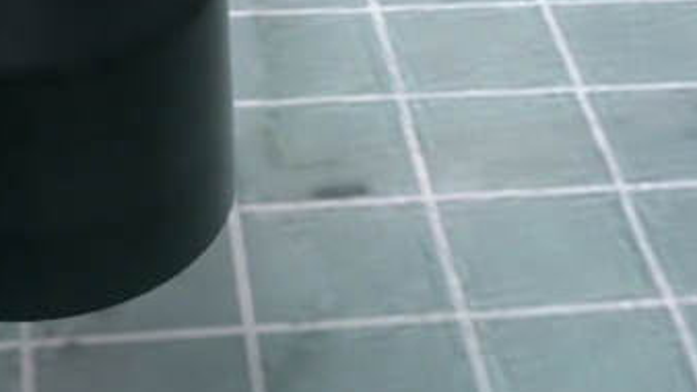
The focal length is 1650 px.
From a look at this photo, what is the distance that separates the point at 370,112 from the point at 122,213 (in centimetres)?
15.4

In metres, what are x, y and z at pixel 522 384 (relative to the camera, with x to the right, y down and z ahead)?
(0.037, 0.040, 0.351)

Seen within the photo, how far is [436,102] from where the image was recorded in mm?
422

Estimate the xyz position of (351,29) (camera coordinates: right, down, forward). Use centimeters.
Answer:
(0.1, -4.4, 44.2)

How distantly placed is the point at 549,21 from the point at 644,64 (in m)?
0.029

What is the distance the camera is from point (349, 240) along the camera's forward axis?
0.381m

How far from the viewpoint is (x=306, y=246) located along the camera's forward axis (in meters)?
0.378

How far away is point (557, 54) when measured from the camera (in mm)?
441

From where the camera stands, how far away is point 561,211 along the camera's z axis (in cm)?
39.4

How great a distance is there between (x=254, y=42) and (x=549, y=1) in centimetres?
8.5

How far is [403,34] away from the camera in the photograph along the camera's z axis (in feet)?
1.452

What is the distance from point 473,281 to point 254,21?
0.109 meters

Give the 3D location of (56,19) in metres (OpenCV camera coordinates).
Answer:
(-0.044, -0.026, 0.247)

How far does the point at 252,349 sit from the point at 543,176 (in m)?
0.092

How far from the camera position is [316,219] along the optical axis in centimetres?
38.5

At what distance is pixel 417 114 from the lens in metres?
0.417

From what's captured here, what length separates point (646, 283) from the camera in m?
0.377
